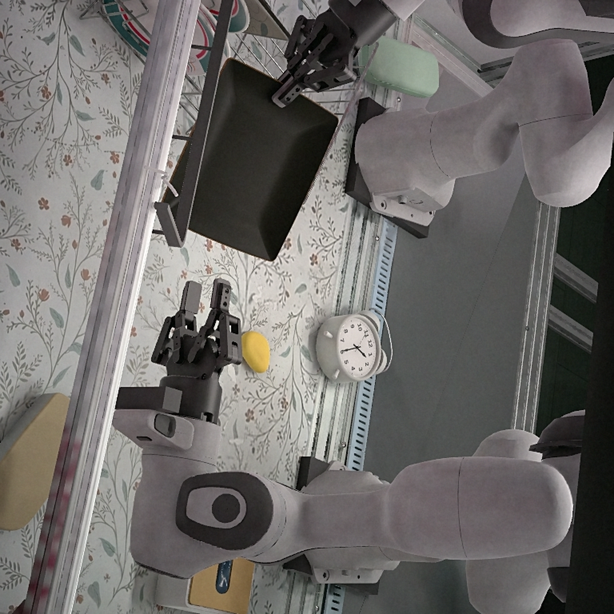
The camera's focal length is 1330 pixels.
does the metal wire dish rack seen at (126, 12) sit further than 3.4 m away from the lens
Yes or no?
no
What's the depth to the white alarm clock seen at (350, 354)?
2.06 m
Judge whether the spot at pixel (302, 421) lies more than 2.7 m away from the camera. Yes or no?
no
what depth is the spot at pixel (194, 389) at
1.54 m
Depth-wise, the spot at pixel (126, 160) or the spot at pixel (25, 348): which comes first?
the spot at pixel (126, 160)
For my depth test, please say which of the spot at pixel (368, 17) and the spot at pixel (379, 210) is the farther object.
the spot at pixel (379, 210)
depth from camera for the spot at pixel (307, 154)
1.67 m
